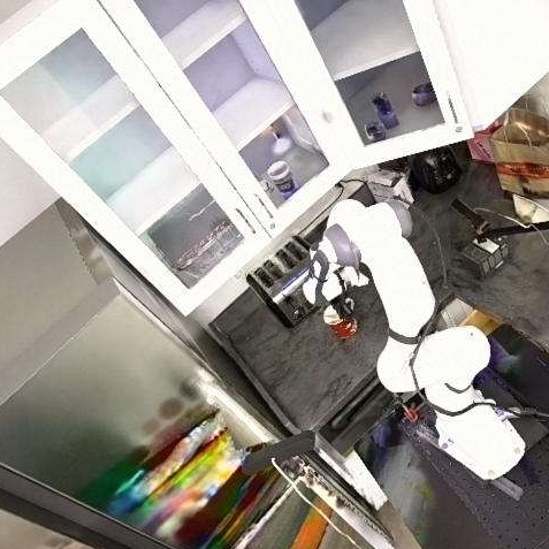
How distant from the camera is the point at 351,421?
2.076 metres

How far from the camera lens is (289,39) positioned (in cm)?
144.1

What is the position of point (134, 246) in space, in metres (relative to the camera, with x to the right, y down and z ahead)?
(-0.391, -0.078, 1.502)

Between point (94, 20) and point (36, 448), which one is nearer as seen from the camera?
point (36, 448)

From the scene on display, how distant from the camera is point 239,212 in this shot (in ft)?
5.206

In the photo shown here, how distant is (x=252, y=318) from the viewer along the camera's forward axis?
87.74 inches

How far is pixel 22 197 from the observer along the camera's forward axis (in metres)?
1.642

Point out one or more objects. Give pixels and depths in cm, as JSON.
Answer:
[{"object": "paper bag", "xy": [544, 165], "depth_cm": 167.7}]

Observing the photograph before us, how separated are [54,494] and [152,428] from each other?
0.278 meters

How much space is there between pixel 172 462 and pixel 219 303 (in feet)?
2.921

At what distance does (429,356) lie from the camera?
1.164m

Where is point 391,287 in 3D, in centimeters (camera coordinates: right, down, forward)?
(25.3, 2.7, 114.0)

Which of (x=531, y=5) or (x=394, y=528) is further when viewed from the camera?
(x=394, y=528)

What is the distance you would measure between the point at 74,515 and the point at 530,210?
1690mm

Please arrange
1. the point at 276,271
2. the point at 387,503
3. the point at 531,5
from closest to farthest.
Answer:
1. the point at 531,5
2. the point at 276,271
3. the point at 387,503

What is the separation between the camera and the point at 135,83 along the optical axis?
131.4 centimetres

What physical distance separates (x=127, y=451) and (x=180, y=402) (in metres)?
0.160

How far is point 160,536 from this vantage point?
4.720 ft
